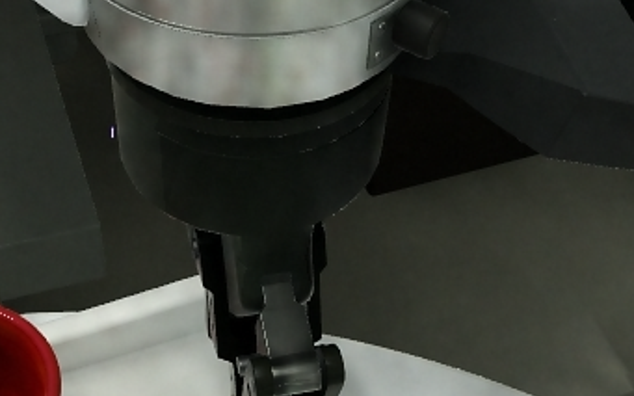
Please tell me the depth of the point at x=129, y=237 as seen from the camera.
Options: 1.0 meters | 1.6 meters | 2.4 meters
1.6 meters
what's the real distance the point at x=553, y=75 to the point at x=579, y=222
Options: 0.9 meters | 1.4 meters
1.4 meters
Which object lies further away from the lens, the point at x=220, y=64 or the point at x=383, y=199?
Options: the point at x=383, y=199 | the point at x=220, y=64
the point at x=383, y=199
